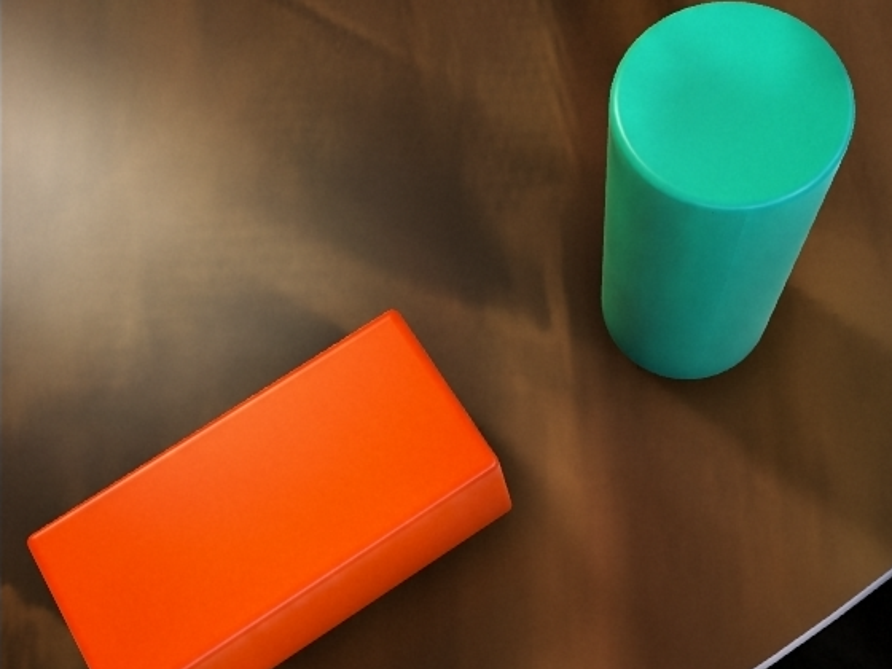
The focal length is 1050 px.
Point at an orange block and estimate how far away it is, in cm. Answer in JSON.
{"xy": [172, 639], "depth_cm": 13.8}
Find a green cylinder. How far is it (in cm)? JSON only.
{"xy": [735, 195], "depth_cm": 11.9}
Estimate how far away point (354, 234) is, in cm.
19.0
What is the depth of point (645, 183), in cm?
12.2
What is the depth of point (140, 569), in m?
0.14
